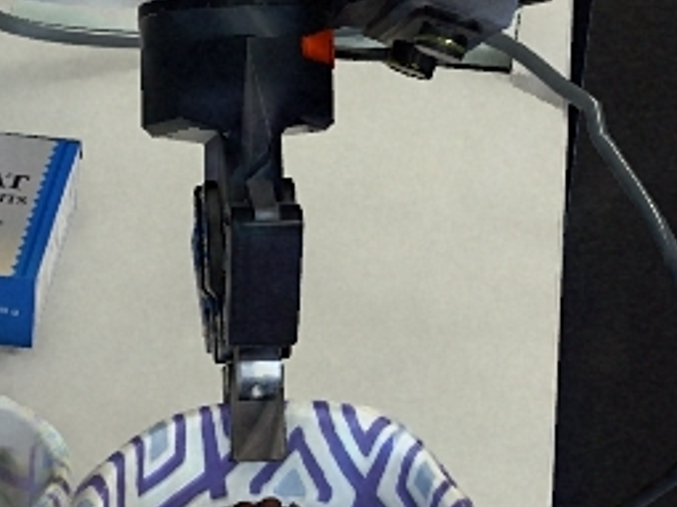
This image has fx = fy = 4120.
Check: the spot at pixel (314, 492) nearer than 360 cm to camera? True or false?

true

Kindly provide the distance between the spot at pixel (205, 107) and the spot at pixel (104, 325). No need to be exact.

56 cm

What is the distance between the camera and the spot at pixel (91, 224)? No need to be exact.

218 cm

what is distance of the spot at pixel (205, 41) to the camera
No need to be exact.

155 cm

